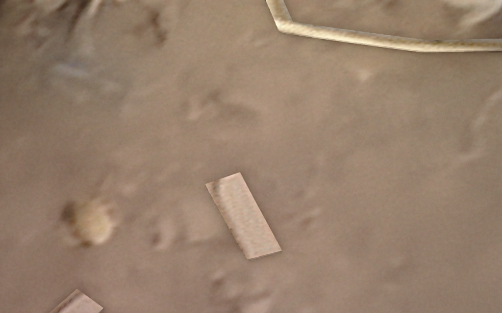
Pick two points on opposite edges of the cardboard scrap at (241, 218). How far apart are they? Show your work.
True span ≈ 2.4 cm
Edges: (227, 226), (259, 209)
Span in the image = √((259 − 227)² + (226 − 209)²) = 36 px
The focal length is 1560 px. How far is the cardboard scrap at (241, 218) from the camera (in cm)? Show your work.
Distance = focal length × true span ÷ span in the image = 1560 × 2.4 ÷ 36 = 104.0 cm
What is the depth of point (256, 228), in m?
1.02
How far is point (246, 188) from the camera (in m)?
1.04
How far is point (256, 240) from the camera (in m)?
1.01
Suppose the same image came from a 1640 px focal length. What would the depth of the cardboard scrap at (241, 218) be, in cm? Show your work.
Distance = focal length × true span ÷ span in the image = 1640 × 2.4 ÷ 36 = 109.3 cm
